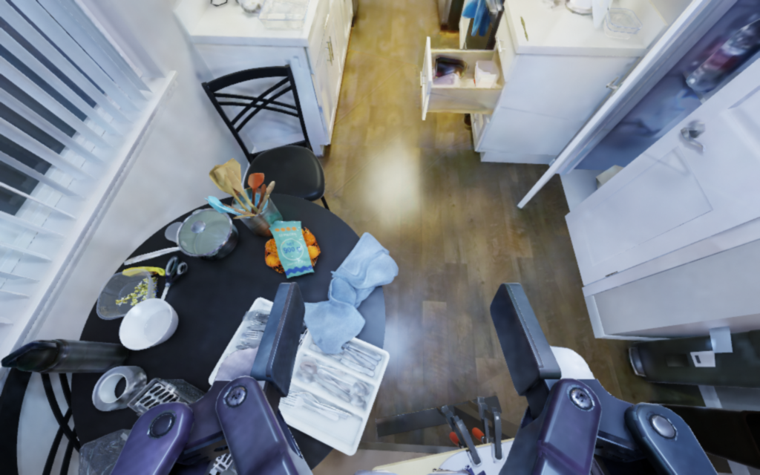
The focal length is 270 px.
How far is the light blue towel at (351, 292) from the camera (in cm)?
96.8
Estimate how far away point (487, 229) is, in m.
1.927
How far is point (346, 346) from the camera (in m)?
0.913
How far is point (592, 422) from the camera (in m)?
0.073
